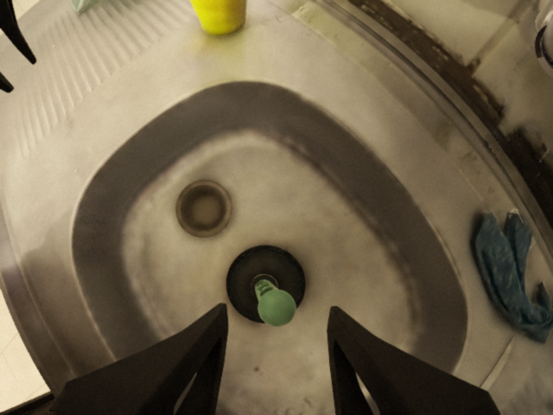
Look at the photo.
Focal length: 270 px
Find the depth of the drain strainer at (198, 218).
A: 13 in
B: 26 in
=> A
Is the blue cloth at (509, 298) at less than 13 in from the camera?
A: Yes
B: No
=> A
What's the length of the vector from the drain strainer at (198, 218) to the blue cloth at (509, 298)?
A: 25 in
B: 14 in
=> B
